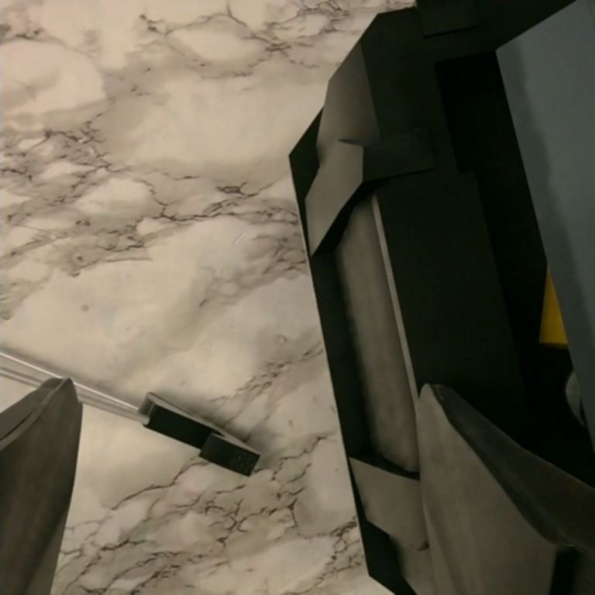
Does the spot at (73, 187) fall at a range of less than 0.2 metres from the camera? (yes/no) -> no
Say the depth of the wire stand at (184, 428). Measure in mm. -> Somewhere near 339 millimetres.
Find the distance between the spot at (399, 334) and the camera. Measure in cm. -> Roughly 17.4 centimetres.
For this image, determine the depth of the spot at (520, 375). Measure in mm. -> Maybe 161 millimetres.
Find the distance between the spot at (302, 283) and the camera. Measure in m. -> 0.374 metres, roughly.
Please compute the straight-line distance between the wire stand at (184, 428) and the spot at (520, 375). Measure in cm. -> About 21.7 centimetres.
